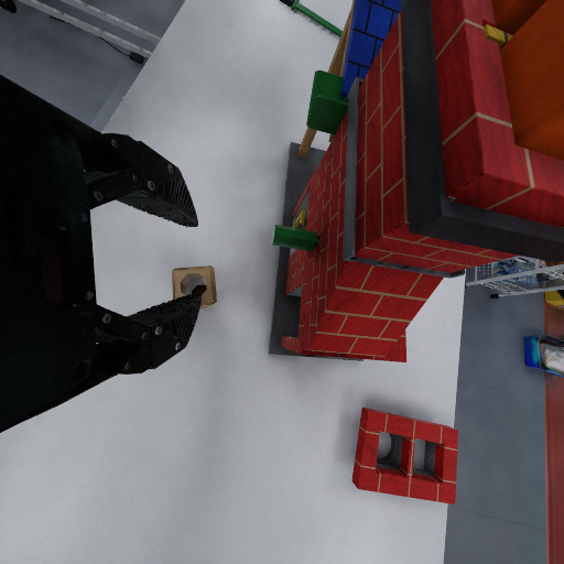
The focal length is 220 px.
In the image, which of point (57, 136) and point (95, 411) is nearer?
point (57, 136)

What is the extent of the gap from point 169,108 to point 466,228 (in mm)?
417

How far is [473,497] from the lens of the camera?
1.136 m

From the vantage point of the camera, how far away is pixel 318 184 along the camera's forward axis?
22.0 cm

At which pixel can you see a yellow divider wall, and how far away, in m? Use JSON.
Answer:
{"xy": [492, 32], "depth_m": 0.079}

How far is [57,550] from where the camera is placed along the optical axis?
21.4cm

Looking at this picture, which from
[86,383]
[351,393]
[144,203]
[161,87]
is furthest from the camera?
[161,87]

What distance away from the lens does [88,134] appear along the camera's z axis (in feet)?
0.291

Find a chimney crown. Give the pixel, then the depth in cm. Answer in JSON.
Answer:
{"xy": [407, 477], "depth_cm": 26.8}

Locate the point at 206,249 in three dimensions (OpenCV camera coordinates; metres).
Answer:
(-0.101, -0.044, 0.302)

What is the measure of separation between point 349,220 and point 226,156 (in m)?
0.280

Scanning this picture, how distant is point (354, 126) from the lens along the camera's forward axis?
0.485ft

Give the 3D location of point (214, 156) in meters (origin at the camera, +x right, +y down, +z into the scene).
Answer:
(-0.100, -0.184, 0.331)

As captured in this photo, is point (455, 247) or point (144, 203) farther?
point (144, 203)

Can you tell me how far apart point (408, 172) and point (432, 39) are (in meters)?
0.055

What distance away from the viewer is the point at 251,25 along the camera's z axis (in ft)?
1.304

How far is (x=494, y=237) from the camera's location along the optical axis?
8.4 cm

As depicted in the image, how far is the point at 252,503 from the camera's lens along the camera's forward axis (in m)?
0.255

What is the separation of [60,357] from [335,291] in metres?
0.133

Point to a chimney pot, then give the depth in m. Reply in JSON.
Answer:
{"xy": [187, 279], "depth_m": 0.241}
